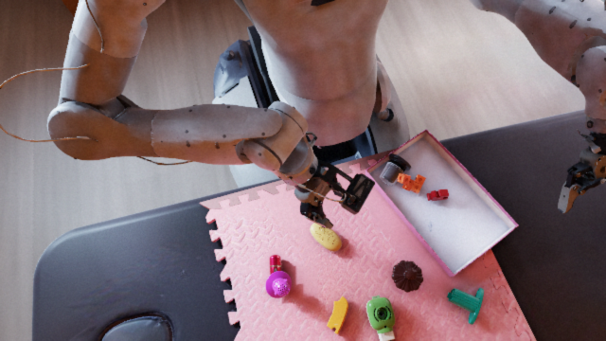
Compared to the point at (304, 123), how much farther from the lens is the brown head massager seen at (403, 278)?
16.4 cm
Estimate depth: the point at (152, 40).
183.1 cm
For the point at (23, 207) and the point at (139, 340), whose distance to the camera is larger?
The point at (23, 207)
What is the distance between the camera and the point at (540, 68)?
171.3 cm
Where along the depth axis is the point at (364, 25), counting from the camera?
62.2 cm
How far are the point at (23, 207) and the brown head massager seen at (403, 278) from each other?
149.6 cm
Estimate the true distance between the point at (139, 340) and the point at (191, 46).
138.3 cm
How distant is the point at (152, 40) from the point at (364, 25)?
151.2 cm
